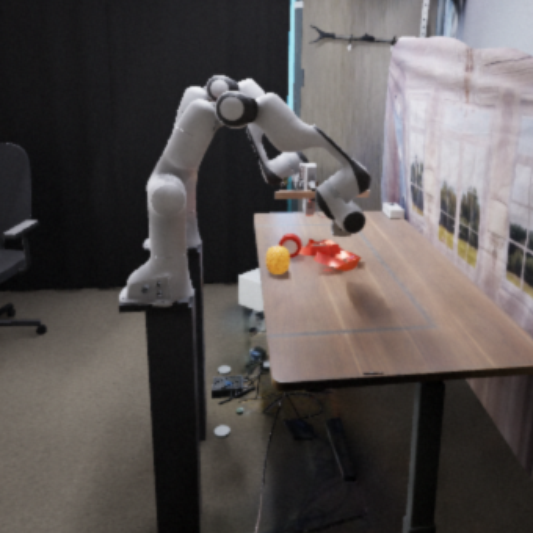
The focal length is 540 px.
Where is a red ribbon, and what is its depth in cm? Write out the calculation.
Pixel: (322, 253)
Edge pixels: (279, 241), (358, 260)
Span in pixels = sqrt((358 - 279)**2 + (260 - 241)**2) = 81 px
Physical span ~ 31.8 cm
Distance = focal length * physical span / span in pixels = 540 * 31.8 / 81 = 212.0 cm
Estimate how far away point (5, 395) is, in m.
2.64
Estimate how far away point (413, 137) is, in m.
2.44
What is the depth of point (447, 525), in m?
1.95
